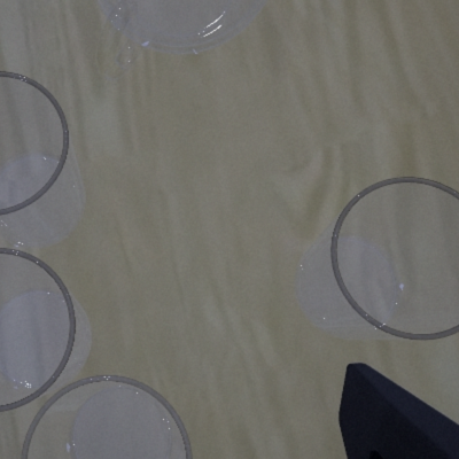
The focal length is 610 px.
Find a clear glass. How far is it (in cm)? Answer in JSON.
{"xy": [440, 275], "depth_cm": 23.3}
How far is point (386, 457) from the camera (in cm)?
9.1
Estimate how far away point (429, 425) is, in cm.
8.2
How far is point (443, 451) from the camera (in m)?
0.075
